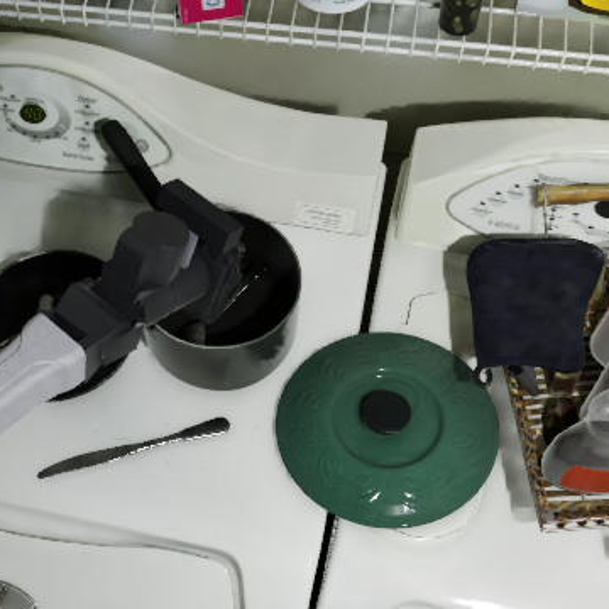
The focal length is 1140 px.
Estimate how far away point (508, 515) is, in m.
1.235
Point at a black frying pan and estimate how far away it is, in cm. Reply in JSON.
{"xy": [43, 274], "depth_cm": 142.6}
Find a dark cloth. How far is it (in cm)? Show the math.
Pixel: (520, 274)
Edge pixels: (472, 315), (586, 307)
Apparent size = sqrt((586 - 472)**2 + (315 - 307)**2) = 114 px
Actual size ~ 12.7 cm
Depth = focal length * actual size / apparent size = 1140 * 12.7 / 114 = 127.0 cm
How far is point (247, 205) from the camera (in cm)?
145.1
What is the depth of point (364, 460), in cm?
125.1
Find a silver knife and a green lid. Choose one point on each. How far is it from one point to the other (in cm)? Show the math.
Silver knife: pixel (193, 432), depth ~ 131.2 cm
Green lid: pixel (345, 432), depth ~ 127.4 cm
Gap across the image ~ 16.8 cm
Depth gap = 131.2 - 127.4 = 3.8 cm
Distance = sqrt(gap across the image**2 + depth gap**2) = sqrt(16.8**2 + 3.8**2) = 17.2 cm
